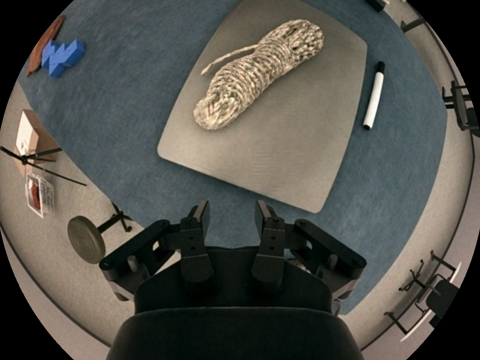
(1) How far ahead, along the approach direction, is the white marker located at column 373, row 101 from the gripper fingers? In cm, please. Return JSON.
Solution: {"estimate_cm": 5.5}
(2) I need the approach-axis distance from the fingertips to pixel column 312, row 191. In cm, please. Return JSON.
Solution: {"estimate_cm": 4.0}
(3) For alignment with the white marker located at column 373, row 101, what lateral step should the arm take? In cm, please. Return JSON. Use signs: + is left.
Solution: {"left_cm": -21.2}
(4) need to line the fingers up with pixel column 130, row 153, which way, left or right? Return JSON.
Solution: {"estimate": "left"}
(5) How far would the fingers have to move in a straight line to touch pixel column 230, row 37? In cm, please. Return JSON.
Solution: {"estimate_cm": 20.2}
(6) In the wrist camera image, what side-to-side and up-down translation aligns the tool tip with pixel column 312, row 191? In cm, please. Return JSON. Use signs: + is left and up.
Solution: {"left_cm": -9.8, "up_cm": 0.5}
